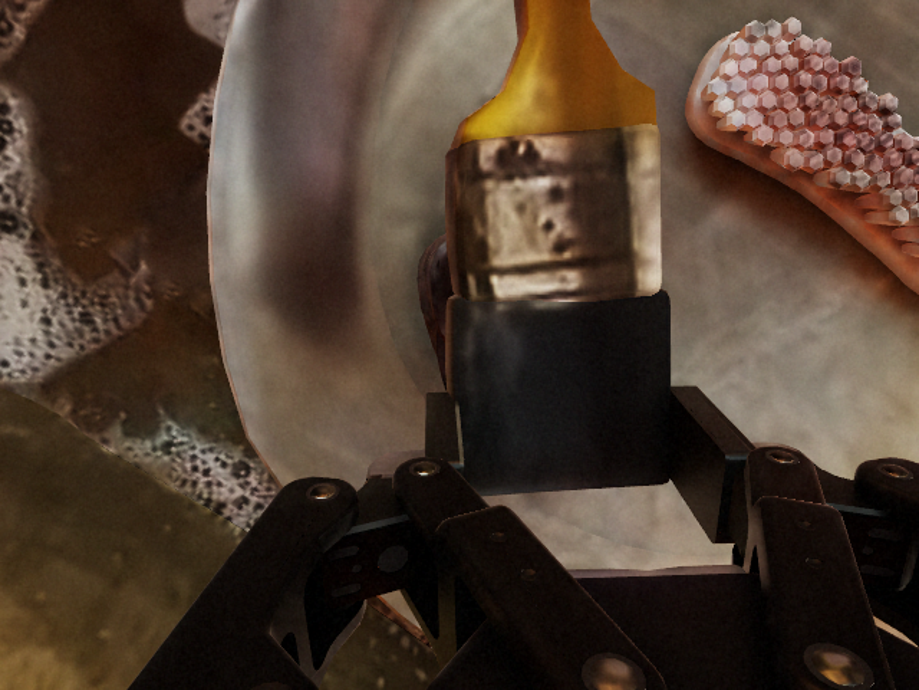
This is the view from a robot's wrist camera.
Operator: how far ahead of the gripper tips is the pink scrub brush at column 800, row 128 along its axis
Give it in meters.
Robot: ~0.114 meters.
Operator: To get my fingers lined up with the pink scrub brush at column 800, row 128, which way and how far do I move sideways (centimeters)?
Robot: Right: 11.6 centimeters.
